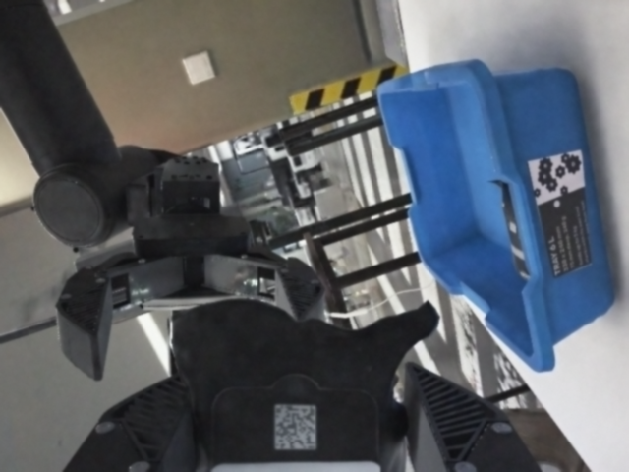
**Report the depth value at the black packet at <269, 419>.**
16.8 cm.

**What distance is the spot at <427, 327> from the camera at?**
17.0 cm.

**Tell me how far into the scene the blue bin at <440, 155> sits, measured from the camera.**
65.5 cm.

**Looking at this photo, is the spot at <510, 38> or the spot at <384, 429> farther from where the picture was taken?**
The spot at <510, 38>.

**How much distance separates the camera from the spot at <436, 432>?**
15.2 cm.

